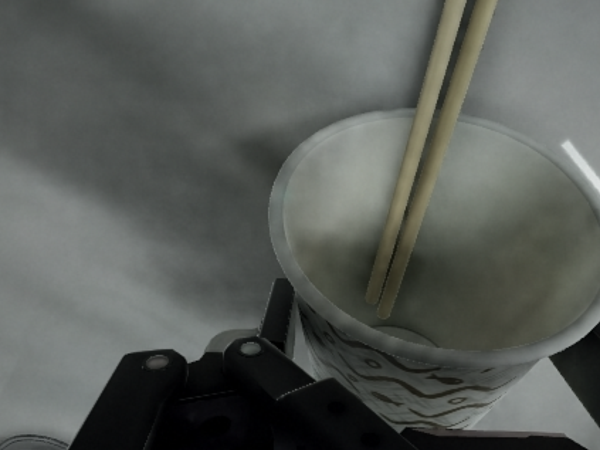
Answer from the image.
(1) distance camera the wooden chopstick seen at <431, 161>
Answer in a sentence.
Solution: Relative to the camera, the wooden chopstick seen at <431, 161> sits at a depth of 163 millimeters.
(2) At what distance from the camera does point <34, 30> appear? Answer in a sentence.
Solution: Judging by eye, point <34, 30> is 155 millimeters from the camera.
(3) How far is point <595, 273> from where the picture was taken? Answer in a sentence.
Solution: Point <595, 273> has a depth from the camera of 124 millimeters.
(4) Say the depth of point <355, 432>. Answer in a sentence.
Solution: Point <355, 432> is at a depth of 83 millimeters.
